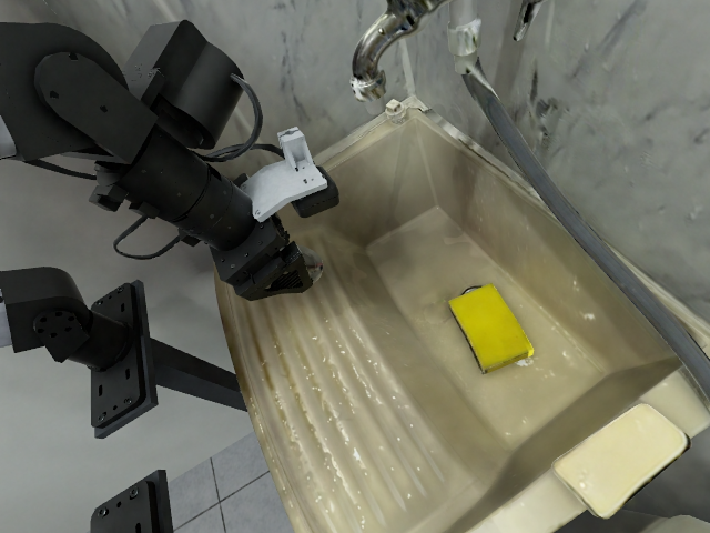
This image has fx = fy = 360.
Camera-to-yellow sponge at 492,347 range? Reply in plain English.

Estimated at 511 mm.

Does the point at 361,89 appear closer to the camera than the grey hose at 575,227 in this picture? Yes or no?

yes

Tell me the distance between the cream soap bar at 659,444 and the small white plug at 392,108. Reply in plain English.

About 484 mm.

